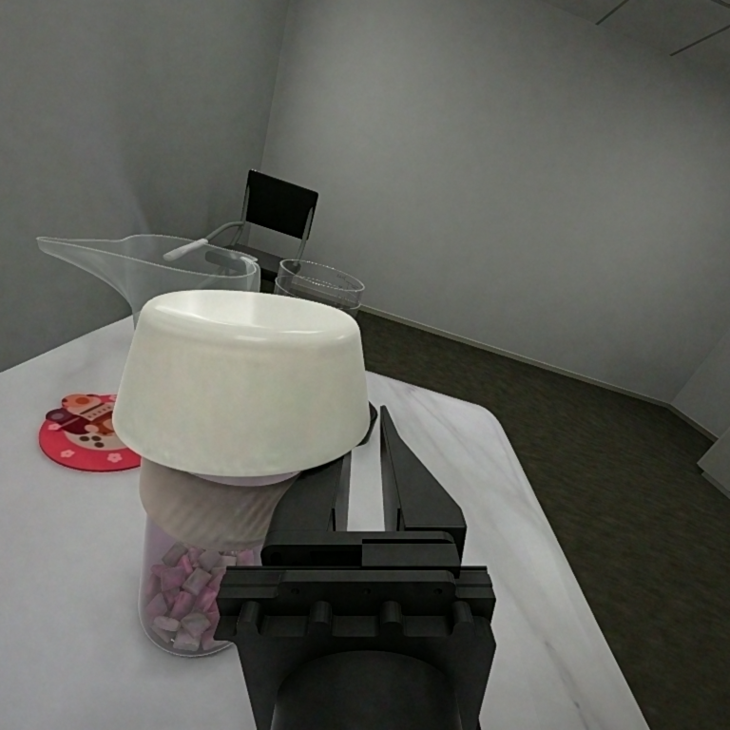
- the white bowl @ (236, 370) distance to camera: 12 centimeters.
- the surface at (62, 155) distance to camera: 119 centimeters.
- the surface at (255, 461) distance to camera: 13 centimeters.
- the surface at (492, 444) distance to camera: 56 centimeters.
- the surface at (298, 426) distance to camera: 13 centimeters.
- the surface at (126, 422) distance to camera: 13 centimeters.
